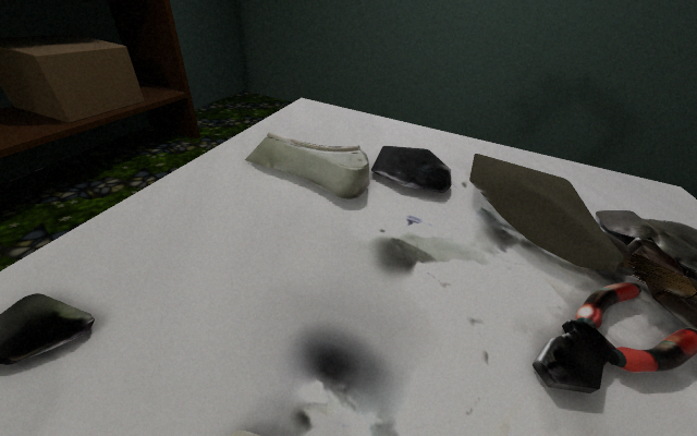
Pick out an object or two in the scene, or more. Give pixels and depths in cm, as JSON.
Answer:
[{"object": "flat black slab", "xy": [424, 166], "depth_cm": 39.2}, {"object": "small flat grey slab", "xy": [626, 218], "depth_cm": 33.8}, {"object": "red handled pliers", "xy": [562, 359], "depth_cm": 18.8}, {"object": "paintbrush", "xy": [676, 281], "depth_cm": 23.6}, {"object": "flat olive-brown slab", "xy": [578, 241], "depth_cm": 28.3}]

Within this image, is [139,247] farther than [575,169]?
No

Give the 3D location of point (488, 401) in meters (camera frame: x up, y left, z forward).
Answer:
(-0.118, -0.090, 0.172)

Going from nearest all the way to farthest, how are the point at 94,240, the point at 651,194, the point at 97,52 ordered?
the point at 94,240
the point at 651,194
the point at 97,52

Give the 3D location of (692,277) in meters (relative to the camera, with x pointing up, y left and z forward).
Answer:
(-0.059, -0.339, 0.264)

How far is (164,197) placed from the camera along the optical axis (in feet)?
0.918

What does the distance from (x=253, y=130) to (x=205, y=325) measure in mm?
335

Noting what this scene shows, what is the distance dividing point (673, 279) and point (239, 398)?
14.40 inches

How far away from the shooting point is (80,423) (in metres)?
0.138

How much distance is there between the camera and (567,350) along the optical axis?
7.63 inches

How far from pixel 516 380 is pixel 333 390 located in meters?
0.126

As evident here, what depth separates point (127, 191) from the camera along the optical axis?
1.056 metres

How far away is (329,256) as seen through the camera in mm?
248

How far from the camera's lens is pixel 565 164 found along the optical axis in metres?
0.504

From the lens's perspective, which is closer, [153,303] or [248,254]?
[153,303]

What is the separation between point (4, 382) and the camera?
147 millimetres

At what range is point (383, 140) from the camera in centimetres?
47.5

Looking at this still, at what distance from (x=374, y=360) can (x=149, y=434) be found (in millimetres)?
129
